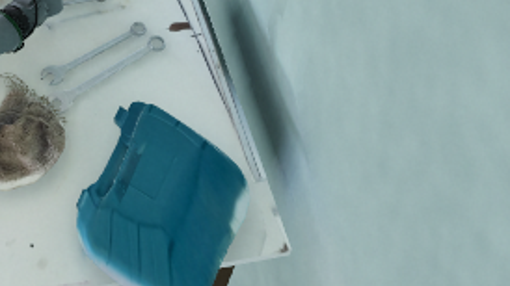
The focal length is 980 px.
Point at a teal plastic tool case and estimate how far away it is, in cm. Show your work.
Position in the image: (157, 214)
Opposite edges: (95, 183), (230, 244)
Size in the image = sqrt((230 - 95)^2 + (244 - 183)^2) = 148 px
Actual size: about 23.9 cm
Depth = focal length * actual size / size in the image = 980 * 23.9 / 148 = 158.3 cm
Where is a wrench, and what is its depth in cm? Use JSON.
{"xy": [64, 95], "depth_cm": 172.8}
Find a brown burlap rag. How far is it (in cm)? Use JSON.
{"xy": [28, 155], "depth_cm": 162.8}
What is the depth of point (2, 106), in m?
1.706
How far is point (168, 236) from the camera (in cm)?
151.4
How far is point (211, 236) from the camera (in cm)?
154.9
